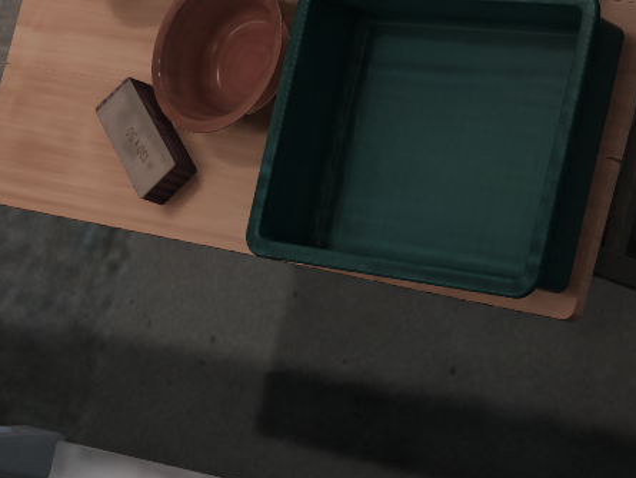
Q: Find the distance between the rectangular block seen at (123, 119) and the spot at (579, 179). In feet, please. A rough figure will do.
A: 2 feet
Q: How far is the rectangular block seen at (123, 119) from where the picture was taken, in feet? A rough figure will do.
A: 9 feet
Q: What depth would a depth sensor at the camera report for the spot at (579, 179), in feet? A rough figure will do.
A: 8 feet
